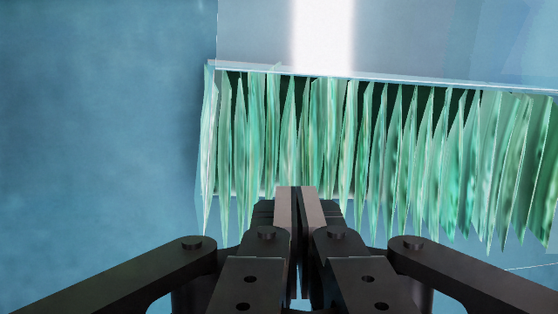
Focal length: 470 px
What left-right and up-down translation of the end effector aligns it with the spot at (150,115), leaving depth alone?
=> 8.9 centimeters to the left, then 0.7 centimeters up
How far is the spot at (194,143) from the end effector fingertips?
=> Around 17.1 centimeters
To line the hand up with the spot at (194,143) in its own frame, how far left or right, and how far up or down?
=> 6.2 centimeters to the left, then 1.3 centimeters down
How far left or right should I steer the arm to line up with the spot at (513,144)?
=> 13.5 centimeters to the right
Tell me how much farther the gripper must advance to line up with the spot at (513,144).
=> Around 12.6 centimeters
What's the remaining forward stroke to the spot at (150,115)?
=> Around 15.4 centimeters
